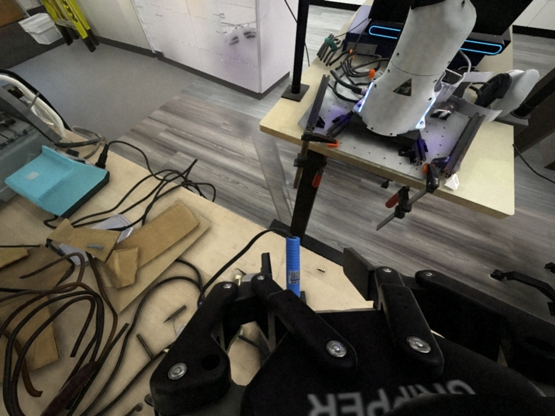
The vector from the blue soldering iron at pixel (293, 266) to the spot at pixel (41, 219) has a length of 59 centimetres.
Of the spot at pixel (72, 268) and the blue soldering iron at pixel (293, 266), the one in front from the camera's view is the blue soldering iron at pixel (293, 266).
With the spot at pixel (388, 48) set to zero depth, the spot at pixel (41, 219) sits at -40 centimetres.
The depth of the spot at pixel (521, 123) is 66 centimetres.
